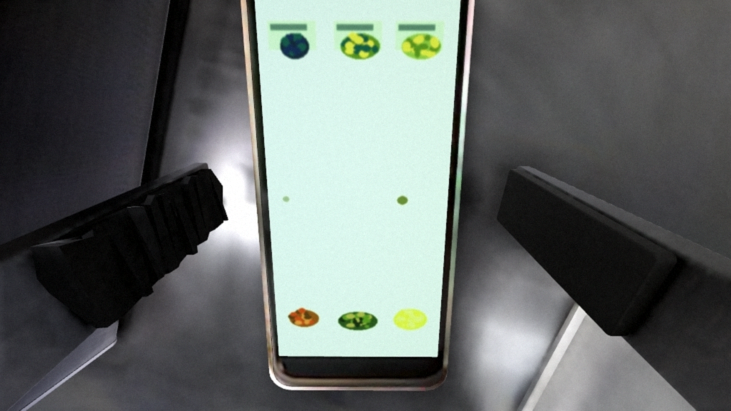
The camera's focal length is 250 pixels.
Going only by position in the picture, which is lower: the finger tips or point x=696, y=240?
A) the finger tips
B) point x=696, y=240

B

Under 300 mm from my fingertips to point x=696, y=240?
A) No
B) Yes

B

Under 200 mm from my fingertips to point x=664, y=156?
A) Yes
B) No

A

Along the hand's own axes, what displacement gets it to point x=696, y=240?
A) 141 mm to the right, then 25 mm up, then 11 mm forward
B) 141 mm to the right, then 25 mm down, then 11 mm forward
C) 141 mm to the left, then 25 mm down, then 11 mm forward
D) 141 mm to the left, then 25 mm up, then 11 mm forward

B

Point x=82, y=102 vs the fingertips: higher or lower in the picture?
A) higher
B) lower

A

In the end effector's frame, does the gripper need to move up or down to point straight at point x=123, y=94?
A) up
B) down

A

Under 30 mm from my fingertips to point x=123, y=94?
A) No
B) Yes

A

